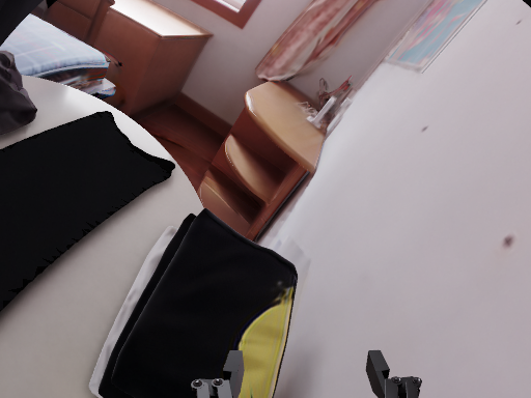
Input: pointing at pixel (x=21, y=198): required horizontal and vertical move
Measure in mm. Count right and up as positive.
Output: -376, +78
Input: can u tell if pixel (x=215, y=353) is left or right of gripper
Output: left
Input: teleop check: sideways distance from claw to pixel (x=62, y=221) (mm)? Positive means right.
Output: -313
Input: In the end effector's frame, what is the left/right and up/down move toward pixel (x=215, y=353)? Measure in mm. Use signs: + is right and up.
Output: -79, -64
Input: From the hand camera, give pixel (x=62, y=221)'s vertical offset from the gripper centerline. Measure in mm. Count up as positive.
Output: +41
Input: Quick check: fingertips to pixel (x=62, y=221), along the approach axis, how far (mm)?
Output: 197
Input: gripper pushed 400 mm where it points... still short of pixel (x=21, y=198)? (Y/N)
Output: N
